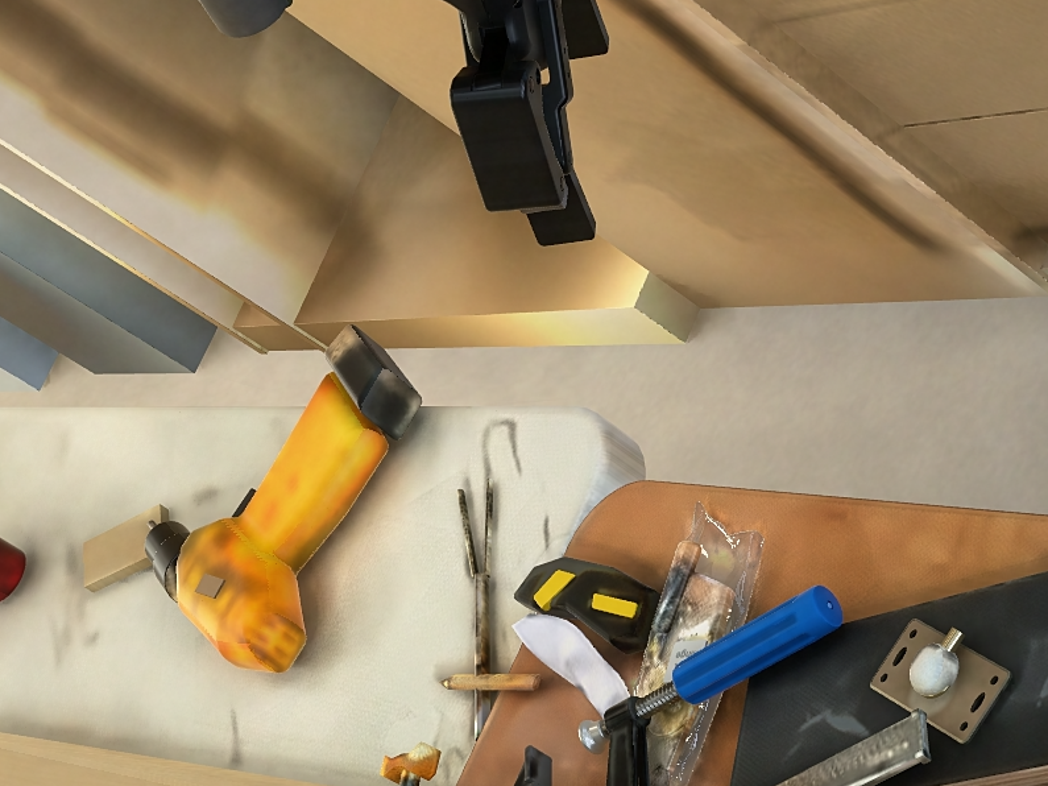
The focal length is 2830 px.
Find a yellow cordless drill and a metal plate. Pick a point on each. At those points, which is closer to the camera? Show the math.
Yellow cordless drill: pixel (261, 546), depth ≈ 189.5 cm
Metal plate: pixel (943, 661), depth ≈ 134.5 cm
Comparison: 134.5 < 189.5
Closer: metal plate
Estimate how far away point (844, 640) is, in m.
1.426
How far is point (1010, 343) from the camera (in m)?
2.736
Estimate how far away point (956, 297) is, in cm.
282.5
